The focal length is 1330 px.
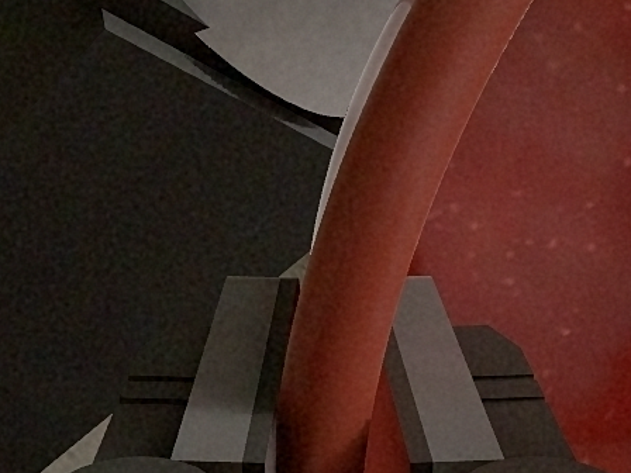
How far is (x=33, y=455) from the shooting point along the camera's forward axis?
617 millimetres

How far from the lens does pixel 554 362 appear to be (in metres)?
0.18

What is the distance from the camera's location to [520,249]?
17.3 cm

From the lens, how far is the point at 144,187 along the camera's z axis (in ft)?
1.61

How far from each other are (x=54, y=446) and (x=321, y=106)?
23.3 centimetres

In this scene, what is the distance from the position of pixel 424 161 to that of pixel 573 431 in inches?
4.14

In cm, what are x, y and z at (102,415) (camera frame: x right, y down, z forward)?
(-9.8, 8.2, 60.4)

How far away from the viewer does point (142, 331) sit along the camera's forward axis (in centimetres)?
56.0

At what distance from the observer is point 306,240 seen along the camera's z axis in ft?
1.76

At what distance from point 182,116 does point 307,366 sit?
1.241ft

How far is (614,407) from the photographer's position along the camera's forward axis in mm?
190

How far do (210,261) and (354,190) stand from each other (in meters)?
0.44

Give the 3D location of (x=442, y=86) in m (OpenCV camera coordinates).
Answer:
(0.009, -0.010, 0.092)

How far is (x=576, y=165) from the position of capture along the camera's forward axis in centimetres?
17.2

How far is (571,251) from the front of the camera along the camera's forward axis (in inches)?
6.93

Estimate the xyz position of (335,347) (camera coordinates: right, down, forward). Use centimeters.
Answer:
(0.1, 0.8, 9.5)

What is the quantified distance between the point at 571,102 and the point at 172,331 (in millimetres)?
70
